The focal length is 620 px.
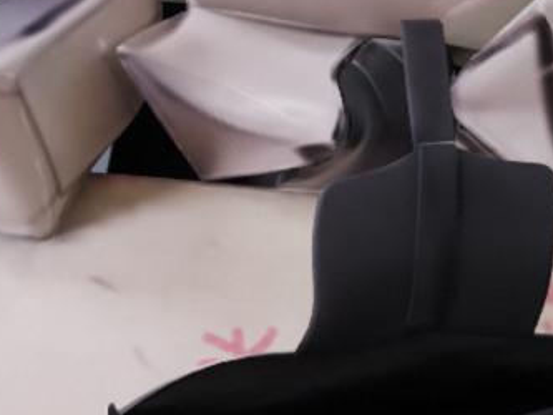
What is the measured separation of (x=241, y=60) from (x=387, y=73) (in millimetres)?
116

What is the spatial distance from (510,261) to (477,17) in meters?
0.323

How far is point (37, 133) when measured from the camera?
0.394 m

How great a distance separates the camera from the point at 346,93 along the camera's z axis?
1.374ft

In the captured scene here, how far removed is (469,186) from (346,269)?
59mm

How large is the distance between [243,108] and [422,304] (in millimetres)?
215

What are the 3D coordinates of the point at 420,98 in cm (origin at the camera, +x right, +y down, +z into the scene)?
(5.8, -4.3, 24.2)

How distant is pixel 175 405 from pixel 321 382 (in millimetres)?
67

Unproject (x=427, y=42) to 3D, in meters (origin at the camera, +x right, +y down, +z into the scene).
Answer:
(0.061, -0.067, 0.245)

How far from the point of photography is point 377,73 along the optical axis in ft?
1.502

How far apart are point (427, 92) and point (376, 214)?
0.054m

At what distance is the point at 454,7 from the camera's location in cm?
50.0

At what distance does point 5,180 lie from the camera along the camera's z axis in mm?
410

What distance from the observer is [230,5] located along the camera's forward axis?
50.1 centimetres

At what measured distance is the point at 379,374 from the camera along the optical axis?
0.301 m

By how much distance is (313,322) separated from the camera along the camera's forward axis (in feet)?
0.813

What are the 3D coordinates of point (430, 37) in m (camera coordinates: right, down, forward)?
(0.063, -0.069, 0.245)

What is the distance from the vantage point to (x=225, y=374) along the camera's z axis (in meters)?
0.238
